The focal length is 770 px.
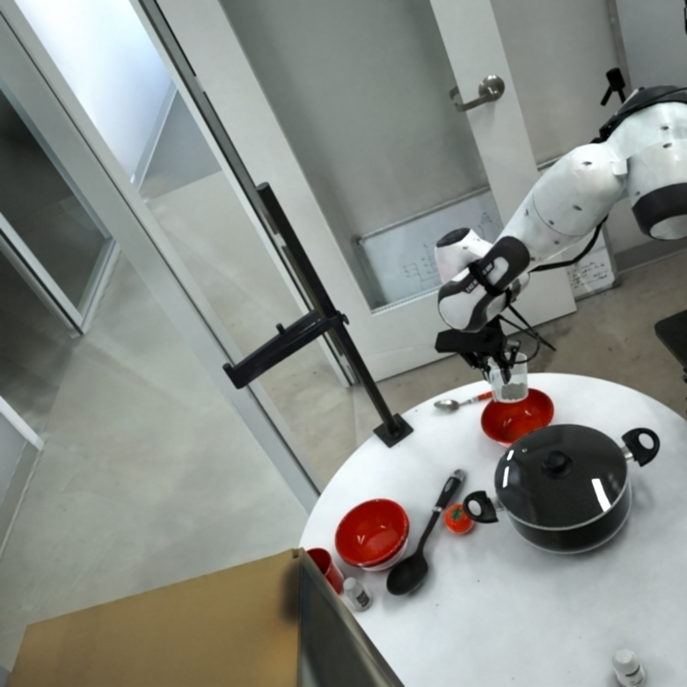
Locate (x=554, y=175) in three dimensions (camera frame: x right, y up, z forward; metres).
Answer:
(0.299, 0.239, 1.098)

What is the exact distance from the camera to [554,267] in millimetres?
1235

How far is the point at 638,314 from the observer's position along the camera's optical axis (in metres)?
2.909

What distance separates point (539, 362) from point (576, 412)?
4.074 feet

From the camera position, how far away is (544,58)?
259.2 cm

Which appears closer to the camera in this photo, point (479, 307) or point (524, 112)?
point (479, 307)

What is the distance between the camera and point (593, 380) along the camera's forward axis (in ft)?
5.779

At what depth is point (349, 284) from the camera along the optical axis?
114.77 inches

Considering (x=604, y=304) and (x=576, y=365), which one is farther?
(x=604, y=304)

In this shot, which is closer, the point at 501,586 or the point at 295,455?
the point at 501,586

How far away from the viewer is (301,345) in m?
1.661

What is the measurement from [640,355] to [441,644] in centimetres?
167.2

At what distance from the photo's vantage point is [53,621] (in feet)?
2.827

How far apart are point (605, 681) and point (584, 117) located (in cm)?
203.0

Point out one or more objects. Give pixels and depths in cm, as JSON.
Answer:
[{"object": "black serving spoon", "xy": [403, 576], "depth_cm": 156.1}, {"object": "red bowl", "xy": [373, 539], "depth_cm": 165.5}, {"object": "black pot", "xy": [599, 535], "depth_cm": 139.3}, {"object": "small white bottle", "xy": [629, 667], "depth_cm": 121.0}, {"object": "glass pot lid", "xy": [554, 478], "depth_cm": 142.4}]

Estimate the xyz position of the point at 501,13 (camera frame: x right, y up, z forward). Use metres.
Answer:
(0.511, 1.066, 2.499)

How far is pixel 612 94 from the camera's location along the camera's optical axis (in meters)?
2.678

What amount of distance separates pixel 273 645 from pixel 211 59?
205.7 cm
